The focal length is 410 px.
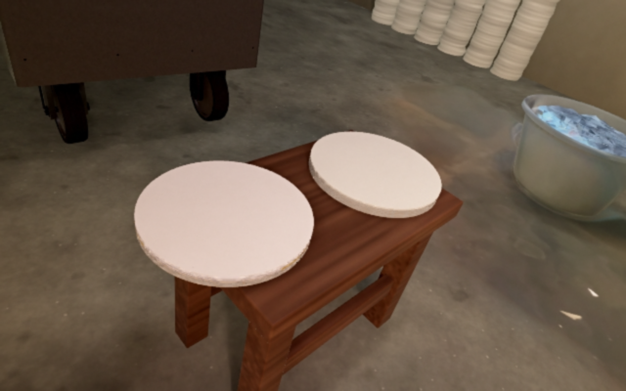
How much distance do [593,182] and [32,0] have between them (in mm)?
1355

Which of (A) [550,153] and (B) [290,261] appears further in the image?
(A) [550,153]

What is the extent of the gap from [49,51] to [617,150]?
1.405 m

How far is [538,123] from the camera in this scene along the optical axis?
3.715 feet

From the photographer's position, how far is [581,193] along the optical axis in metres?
1.147

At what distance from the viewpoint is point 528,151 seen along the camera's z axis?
3.976ft

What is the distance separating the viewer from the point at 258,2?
1023mm

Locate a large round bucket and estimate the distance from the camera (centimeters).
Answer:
(564,190), 116.3 centimeters

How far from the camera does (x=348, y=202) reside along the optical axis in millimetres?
559

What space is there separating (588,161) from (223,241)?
1047 millimetres

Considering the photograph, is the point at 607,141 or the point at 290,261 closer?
the point at 290,261

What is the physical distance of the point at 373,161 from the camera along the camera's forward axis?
637 mm

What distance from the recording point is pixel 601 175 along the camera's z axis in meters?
1.094

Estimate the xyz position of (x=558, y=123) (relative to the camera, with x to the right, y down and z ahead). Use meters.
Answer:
(0.704, -0.206, 1.180)

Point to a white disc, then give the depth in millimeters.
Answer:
(262,208), 498 millimeters

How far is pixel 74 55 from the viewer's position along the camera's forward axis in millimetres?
840

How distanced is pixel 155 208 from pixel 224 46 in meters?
0.695

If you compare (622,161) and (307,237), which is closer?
(307,237)

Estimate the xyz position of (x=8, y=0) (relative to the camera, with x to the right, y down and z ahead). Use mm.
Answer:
(-537, -344, 726)
